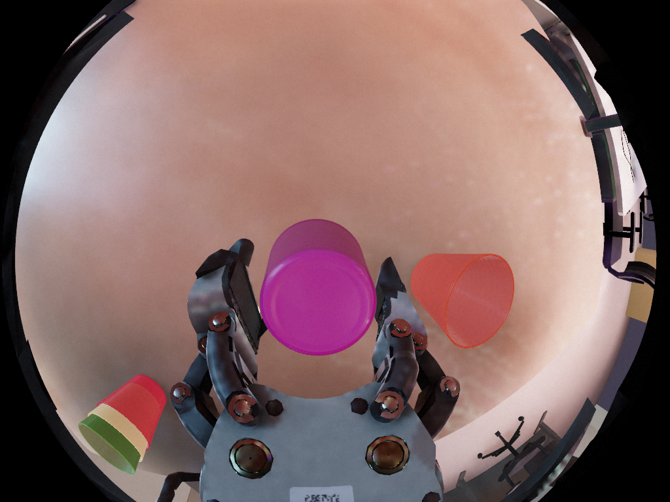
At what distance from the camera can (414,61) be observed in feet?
0.64

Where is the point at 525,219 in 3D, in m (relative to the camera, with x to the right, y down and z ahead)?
(0.263, -0.044, 0.243)

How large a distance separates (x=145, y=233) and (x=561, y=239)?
592mm

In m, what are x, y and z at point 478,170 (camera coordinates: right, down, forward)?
(0.168, -0.094, 0.223)

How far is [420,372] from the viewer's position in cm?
8.3

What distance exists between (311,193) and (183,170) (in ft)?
0.43

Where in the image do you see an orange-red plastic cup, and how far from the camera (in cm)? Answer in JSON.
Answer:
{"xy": [451, 297], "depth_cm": 22.4}

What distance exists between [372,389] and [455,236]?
21.1cm

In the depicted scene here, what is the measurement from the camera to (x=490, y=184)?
228mm

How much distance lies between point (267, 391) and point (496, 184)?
0.996 ft

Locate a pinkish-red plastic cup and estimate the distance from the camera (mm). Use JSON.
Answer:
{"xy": [145, 403], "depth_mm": 160}

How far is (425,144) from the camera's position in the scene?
21.1cm

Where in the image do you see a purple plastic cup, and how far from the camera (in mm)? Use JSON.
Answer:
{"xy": [304, 281], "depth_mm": 101}

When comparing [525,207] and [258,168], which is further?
[525,207]

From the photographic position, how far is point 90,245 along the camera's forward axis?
0.17m

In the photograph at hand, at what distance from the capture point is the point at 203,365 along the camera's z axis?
0.07 m

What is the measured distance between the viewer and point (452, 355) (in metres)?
0.25

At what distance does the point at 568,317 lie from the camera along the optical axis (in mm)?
301

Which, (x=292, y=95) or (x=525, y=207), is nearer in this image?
(x=292, y=95)
